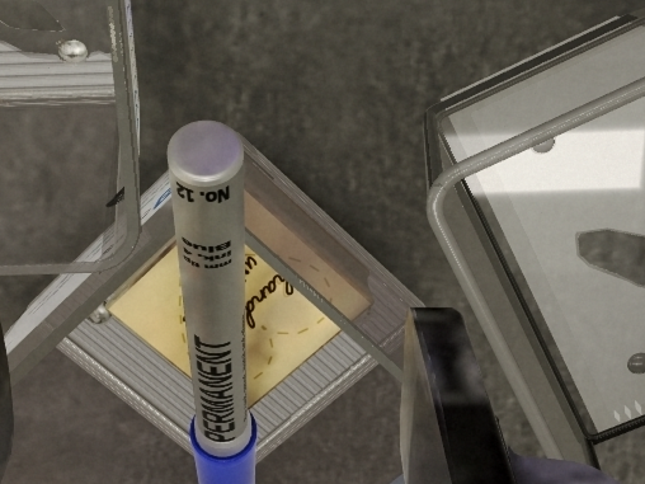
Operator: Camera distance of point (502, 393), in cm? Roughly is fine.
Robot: Maybe 33 cm.
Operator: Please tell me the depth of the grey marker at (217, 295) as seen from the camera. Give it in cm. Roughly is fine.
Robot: About 21 cm.
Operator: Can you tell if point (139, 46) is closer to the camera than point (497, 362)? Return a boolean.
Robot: true
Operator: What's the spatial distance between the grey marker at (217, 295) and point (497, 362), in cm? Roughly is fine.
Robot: Best guess: 13 cm.
